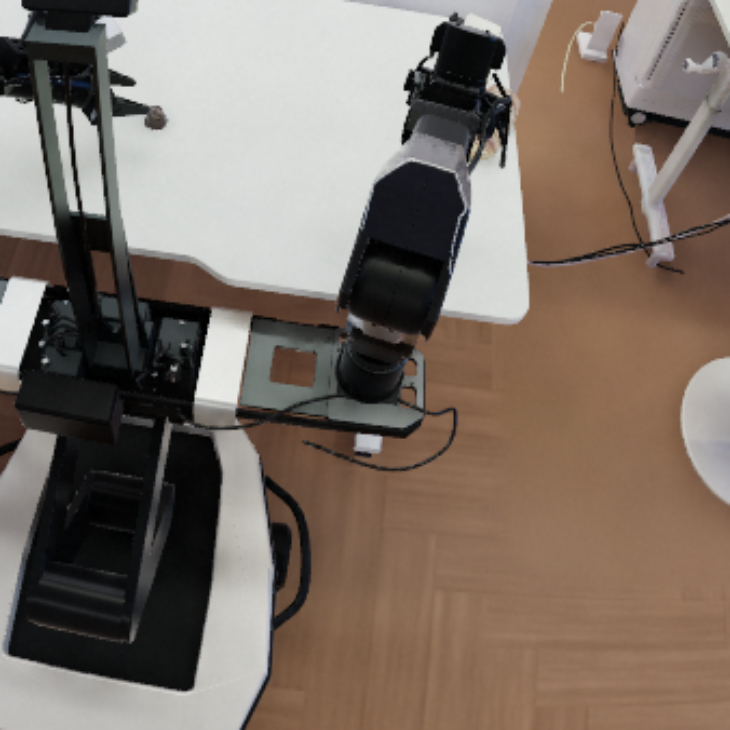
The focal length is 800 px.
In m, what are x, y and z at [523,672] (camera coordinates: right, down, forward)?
(0.340, 0.638, 1.557)

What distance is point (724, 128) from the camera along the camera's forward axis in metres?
2.29

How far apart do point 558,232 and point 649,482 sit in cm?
71.2

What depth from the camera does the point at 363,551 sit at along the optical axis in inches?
63.79

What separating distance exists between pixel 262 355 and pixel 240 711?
0.60m

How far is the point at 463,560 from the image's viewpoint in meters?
1.65

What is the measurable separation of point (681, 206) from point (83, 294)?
188.6 centimetres

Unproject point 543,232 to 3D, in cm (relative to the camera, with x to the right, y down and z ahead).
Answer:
(48.2, -34.5, 208.2)

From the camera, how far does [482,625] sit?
159.0cm

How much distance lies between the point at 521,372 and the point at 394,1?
0.94 metres

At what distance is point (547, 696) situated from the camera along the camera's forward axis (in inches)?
60.69

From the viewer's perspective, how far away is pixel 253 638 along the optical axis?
49.52 inches

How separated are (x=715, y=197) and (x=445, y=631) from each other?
154.6 centimetres

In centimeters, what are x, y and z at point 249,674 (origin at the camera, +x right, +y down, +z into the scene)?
(-17.4, 51.0, 122.9)

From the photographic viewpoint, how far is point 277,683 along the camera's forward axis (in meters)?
1.47

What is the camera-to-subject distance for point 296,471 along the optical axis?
167.3 centimetres

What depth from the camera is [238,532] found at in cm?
133.5
